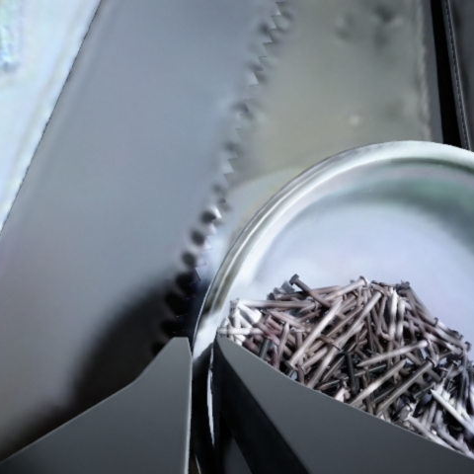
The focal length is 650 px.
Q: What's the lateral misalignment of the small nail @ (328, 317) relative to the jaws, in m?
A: Right: 0.029 m.
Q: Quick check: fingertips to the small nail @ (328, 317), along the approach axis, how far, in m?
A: About 0.023 m.
